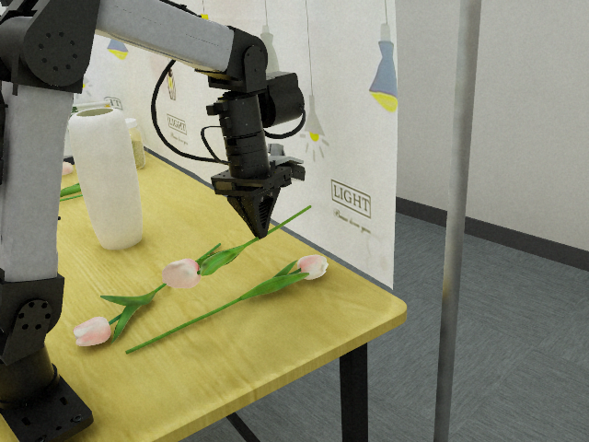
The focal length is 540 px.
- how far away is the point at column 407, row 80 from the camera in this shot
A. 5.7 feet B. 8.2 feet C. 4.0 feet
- B
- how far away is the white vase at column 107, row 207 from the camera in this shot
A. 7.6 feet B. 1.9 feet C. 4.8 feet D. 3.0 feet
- D
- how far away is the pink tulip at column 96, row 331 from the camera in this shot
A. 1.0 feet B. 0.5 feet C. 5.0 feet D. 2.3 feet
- D
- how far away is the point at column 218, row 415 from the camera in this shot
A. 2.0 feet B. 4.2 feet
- A
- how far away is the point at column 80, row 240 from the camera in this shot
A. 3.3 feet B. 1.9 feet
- A
